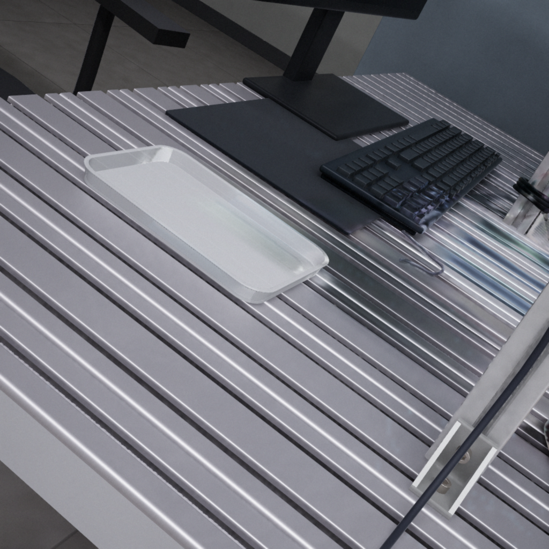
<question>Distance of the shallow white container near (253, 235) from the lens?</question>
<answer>605 mm</answer>
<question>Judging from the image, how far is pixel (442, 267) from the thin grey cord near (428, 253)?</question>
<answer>22 mm</answer>
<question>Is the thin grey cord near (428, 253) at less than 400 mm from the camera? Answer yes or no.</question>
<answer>no</answer>
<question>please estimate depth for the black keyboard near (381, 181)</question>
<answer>786 mm</answer>
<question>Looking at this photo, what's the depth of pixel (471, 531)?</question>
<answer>427 mm</answer>
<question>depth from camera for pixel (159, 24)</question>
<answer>1210 mm</answer>
